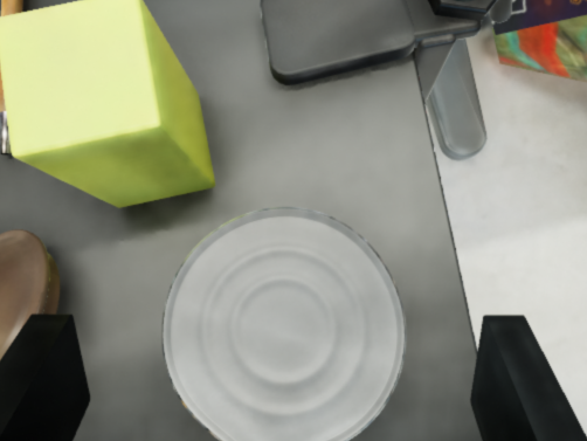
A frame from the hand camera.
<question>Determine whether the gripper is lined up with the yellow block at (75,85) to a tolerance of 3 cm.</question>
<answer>No.</answer>
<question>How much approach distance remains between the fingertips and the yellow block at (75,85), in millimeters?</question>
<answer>18</answer>
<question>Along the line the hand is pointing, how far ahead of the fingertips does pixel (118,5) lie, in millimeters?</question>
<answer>28</answer>
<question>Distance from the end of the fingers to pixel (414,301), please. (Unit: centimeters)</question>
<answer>5.9</answer>
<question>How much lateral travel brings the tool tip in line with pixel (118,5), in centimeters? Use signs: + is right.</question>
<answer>-3.2</answer>
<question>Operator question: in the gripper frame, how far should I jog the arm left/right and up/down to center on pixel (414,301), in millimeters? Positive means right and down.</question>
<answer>[34, 24]</answer>
